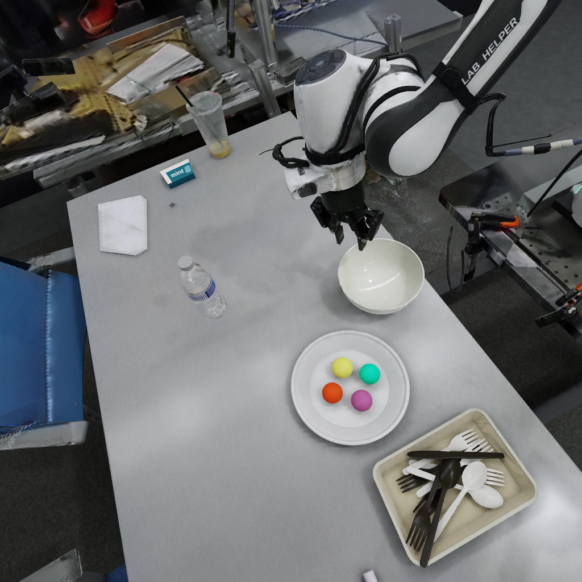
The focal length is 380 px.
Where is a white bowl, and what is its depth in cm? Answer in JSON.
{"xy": [391, 262], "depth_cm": 84.7}
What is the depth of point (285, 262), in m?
0.921
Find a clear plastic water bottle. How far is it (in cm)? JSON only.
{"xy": [205, 289], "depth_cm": 75.4}
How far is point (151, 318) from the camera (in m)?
0.890
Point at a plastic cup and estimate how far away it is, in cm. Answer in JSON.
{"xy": [216, 139], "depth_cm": 109.0}
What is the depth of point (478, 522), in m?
0.593
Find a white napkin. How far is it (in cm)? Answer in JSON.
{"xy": [128, 215], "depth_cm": 107.1}
